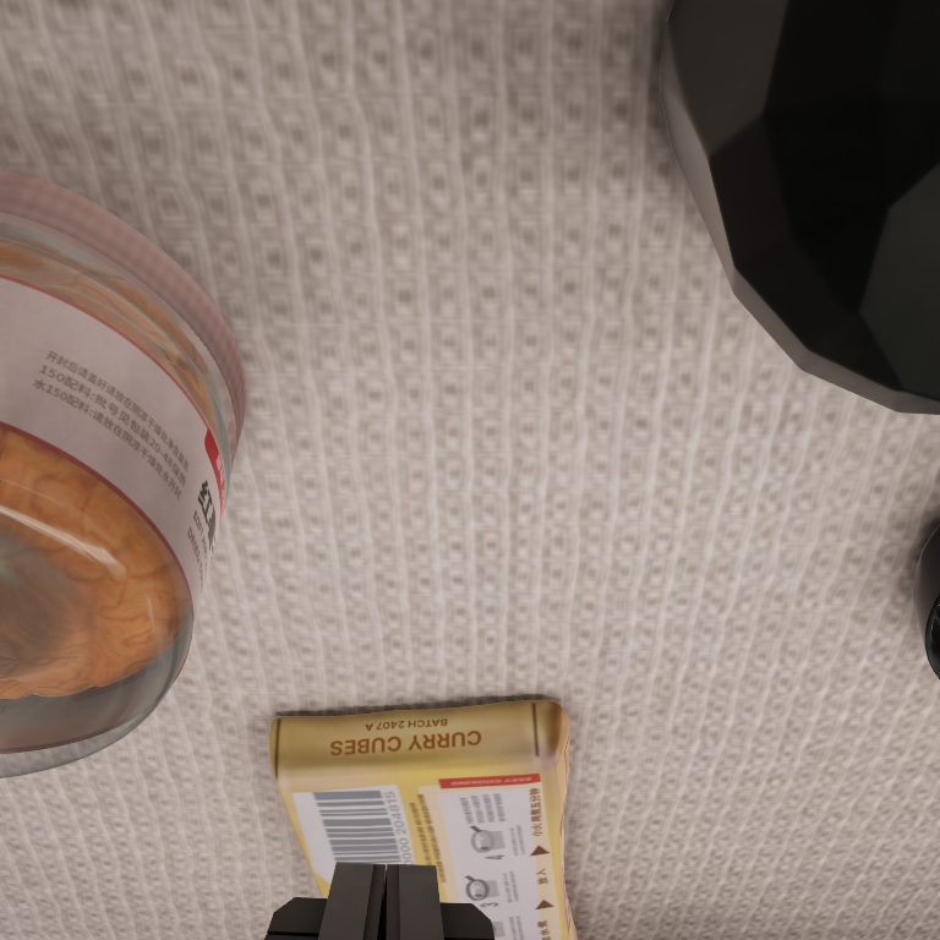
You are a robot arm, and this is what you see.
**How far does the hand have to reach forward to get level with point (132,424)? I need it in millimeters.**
About 29 mm.

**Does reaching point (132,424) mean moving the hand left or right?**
Left, judging by the image.

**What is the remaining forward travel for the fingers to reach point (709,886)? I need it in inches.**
I'd say 8.4 in.

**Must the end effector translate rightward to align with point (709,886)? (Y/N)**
Y

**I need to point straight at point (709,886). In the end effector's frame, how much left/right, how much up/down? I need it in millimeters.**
Move 103 mm to the right and 78 mm down.

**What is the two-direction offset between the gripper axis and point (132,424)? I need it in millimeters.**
To center point (132,424) on the tool axis, the gripper moves 39 mm to the left and 70 mm up.

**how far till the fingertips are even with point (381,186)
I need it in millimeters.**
50 mm in the pointing direction.

